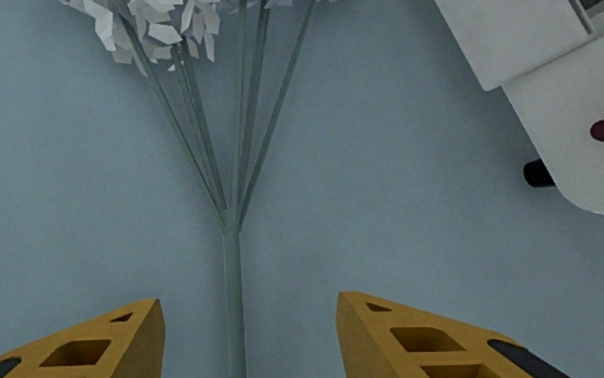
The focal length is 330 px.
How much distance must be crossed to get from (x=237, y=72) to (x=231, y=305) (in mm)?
81

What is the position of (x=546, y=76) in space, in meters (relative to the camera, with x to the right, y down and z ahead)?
(0.100, -0.050, 0.175)

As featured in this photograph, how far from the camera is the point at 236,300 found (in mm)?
112

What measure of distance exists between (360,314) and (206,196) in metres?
0.064

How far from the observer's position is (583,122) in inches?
6.77

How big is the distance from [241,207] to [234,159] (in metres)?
0.019

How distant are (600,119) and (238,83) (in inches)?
6.01

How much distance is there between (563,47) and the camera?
16.3 centimetres

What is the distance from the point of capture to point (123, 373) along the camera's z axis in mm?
55

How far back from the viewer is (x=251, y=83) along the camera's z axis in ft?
0.389

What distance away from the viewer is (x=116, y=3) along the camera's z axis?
0.312 ft

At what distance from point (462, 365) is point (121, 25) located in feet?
0.438

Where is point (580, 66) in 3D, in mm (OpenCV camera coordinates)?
(106, -50, 165)

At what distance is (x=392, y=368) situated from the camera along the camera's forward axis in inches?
2.34

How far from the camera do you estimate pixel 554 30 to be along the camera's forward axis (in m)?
0.162

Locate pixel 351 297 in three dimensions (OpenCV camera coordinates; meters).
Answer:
(0.009, 0.028, 0.088)

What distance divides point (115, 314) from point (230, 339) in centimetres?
5.1

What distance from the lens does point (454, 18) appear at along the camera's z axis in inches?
7.44
